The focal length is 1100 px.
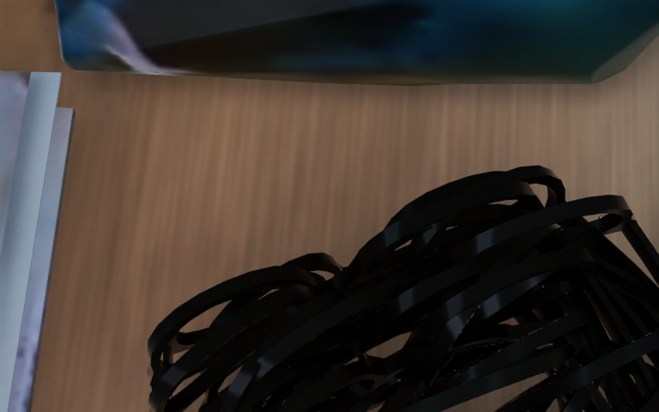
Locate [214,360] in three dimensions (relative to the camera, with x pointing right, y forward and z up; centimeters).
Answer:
(-4.0, 38.4, -5.4)

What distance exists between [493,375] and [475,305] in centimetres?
2.8

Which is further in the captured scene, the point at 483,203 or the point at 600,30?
the point at 600,30

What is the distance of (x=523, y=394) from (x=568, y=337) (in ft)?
0.14

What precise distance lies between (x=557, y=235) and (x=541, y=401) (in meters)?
0.05

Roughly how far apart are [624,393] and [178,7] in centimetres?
21.3

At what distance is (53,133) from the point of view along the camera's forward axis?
0.40m

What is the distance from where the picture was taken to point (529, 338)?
33.3 cm

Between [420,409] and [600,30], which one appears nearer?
[420,409]

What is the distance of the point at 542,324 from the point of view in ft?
1.19

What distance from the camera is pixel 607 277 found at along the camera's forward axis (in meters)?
0.37

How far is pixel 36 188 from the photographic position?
0.39 m

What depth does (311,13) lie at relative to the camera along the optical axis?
1.360 ft

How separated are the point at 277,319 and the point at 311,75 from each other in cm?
12.2

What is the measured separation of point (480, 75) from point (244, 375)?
0.599ft

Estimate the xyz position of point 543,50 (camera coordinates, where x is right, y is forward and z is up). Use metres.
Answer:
(0.084, 0.431, 0.061)

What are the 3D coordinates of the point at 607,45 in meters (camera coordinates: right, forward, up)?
(0.108, 0.430, 0.062)

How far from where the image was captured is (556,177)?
1.166 ft

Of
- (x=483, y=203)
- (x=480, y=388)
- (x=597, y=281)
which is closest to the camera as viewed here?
(x=480, y=388)

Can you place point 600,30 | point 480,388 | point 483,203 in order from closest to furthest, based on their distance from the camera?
point 480,388 < point 483,203 < point 600,30

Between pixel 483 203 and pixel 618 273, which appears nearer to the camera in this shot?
pixel 483 203

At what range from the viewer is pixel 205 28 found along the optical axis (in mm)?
422

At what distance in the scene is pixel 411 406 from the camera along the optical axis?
0.31 metres
